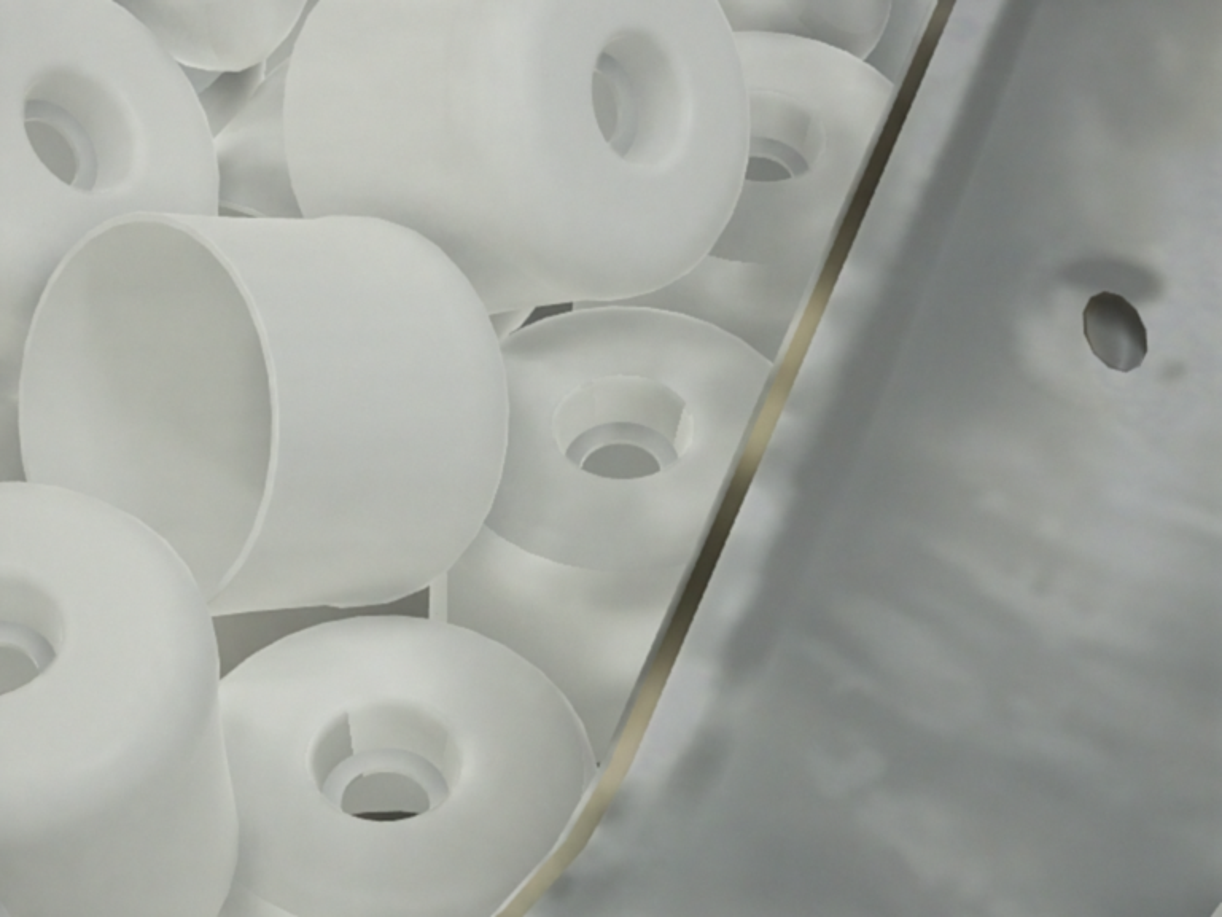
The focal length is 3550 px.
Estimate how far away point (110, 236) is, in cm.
50.4
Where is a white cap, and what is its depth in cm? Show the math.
Location: (145, 378)
Opposite edges: (19, 411), (507, 419)
Size in the image = √((507 − 19)² + (419 − 411)²) = 488 px
Real size ≈ 7.2 cm
Distance = focal length × real size / size in the image = 3550 × 7.2 / 488 = 52.4 cm
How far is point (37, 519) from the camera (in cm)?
45.6
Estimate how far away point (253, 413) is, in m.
0.545
